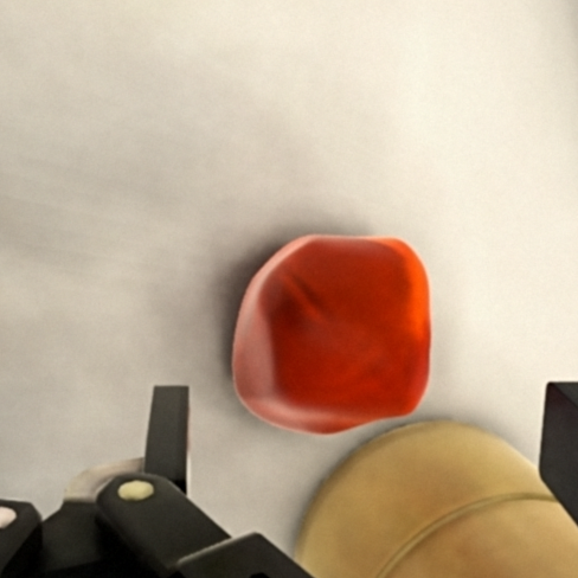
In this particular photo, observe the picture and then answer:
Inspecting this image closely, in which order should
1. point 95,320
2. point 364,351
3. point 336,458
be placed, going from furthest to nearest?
point 336,458 → point 95,320 → point 364,351

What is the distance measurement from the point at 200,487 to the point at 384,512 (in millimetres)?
59

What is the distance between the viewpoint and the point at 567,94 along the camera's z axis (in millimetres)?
262

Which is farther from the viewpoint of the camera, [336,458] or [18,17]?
[336,458]

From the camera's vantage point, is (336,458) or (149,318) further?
(336,458)

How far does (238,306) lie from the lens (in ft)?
0.811

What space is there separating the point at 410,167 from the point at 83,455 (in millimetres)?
136

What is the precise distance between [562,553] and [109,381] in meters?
0.132

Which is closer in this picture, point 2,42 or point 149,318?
point 2,42

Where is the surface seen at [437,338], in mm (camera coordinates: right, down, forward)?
(49, 16, 273)

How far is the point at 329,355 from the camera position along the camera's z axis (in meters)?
0.194

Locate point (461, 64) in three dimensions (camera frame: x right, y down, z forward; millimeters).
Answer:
(53, -70, 248)

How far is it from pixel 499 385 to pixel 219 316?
0.104 meters

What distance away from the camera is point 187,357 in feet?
0.810

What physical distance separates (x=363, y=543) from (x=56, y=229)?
5.05 inches

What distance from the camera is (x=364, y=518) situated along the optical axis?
24.7cm

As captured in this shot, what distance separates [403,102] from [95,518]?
172 mm

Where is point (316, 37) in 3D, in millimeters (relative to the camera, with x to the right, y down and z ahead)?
(8, -74, 231)

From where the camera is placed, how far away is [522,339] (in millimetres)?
283

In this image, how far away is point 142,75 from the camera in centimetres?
21.8

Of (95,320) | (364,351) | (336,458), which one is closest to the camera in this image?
(364,351)

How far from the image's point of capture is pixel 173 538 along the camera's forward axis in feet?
0.336

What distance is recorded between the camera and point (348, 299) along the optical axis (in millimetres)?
196
